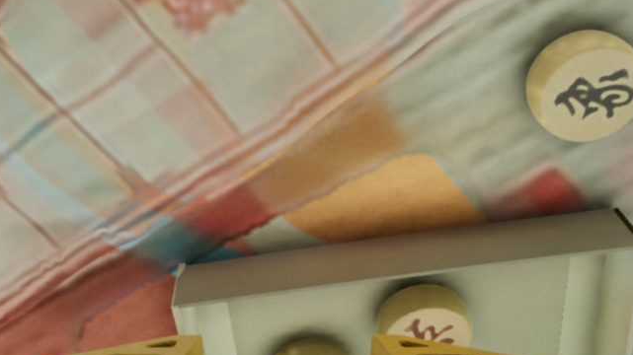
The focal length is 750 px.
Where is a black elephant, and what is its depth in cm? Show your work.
Location: (612, 89)
Opposite edges: (553, 41), (619, 129)
Size in the image = sqrt((619 - 553)^2 + (129 - 41)^2) = 110 px
True size ≈ 2.7 cm
Distance from the camera = focal length * true size / size in the image = 750 * 2.7 / 110 = 18.4 cm
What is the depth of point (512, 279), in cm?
21.4
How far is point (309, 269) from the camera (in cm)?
19.6
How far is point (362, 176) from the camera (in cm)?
19.6
